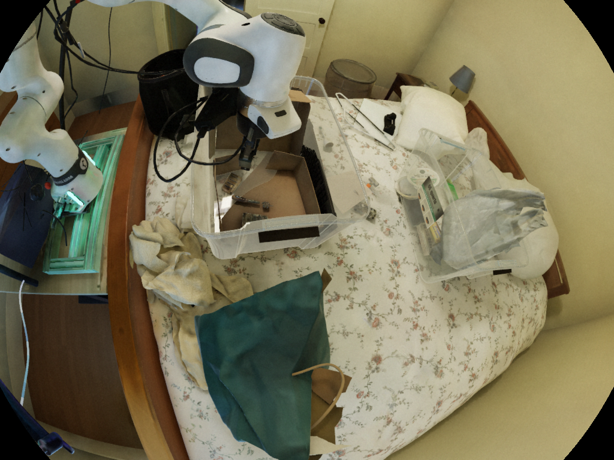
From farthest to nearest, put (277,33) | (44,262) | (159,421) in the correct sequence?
(44,262) > (159,421) > (277,33)

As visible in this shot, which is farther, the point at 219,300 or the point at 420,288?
the point at 420,288

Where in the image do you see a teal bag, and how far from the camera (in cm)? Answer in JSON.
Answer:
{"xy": [244, 345], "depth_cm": 36.5}

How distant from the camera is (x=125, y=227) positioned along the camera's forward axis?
0.477 meters

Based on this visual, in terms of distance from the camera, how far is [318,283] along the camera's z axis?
43.9 centimetres

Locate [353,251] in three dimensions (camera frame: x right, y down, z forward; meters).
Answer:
(0.149, 0.070, 0.752)

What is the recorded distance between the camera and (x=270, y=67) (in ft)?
0.910

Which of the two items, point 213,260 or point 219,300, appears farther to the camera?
point 213,260

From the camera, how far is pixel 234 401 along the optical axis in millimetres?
319

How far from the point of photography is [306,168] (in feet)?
2.395

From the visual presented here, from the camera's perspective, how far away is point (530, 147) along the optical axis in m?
1.105

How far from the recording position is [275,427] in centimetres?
25.6

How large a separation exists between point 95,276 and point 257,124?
631mm

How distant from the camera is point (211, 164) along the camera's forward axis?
340mm

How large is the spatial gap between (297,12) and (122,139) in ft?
5.625

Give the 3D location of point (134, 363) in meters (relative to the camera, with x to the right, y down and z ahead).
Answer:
(-0.382, 0.296, 0.367)

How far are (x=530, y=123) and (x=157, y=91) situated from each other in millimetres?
2172

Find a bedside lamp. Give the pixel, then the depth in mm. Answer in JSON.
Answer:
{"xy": [467, 78], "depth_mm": 1360}

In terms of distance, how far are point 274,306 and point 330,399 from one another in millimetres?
213

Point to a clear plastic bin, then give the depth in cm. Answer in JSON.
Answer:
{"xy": [347, 186], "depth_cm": 59.6}
